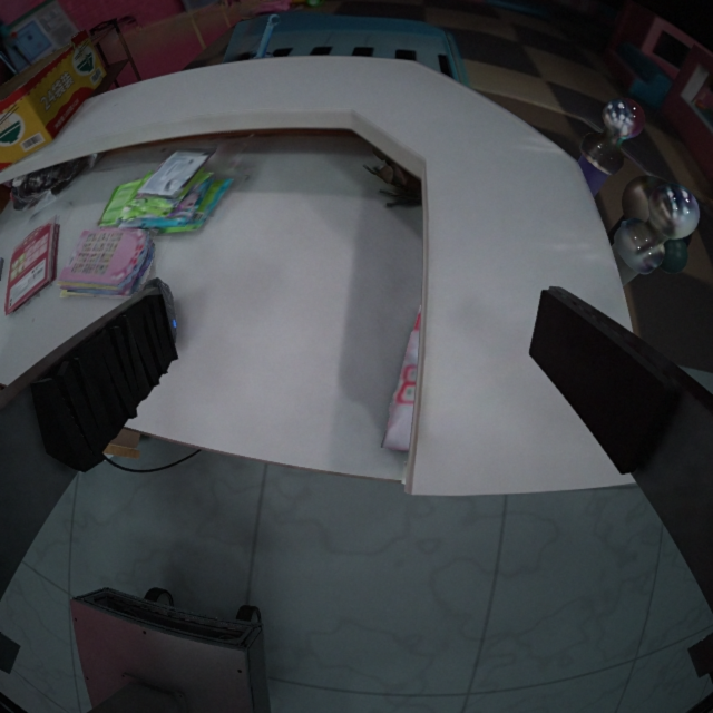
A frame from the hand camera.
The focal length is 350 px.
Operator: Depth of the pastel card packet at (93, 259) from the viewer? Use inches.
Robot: 17.9 inches
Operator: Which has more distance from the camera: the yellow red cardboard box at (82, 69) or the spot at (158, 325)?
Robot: The yellow red cardboard box at (82, 69)
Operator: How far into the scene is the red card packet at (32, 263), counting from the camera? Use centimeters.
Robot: 47.2 centimeters
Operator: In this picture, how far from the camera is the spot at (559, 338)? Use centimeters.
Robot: 7.2 centimeters
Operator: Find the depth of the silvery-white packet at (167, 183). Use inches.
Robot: 16.8 inches
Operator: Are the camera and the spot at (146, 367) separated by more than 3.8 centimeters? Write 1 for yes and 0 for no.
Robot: 1
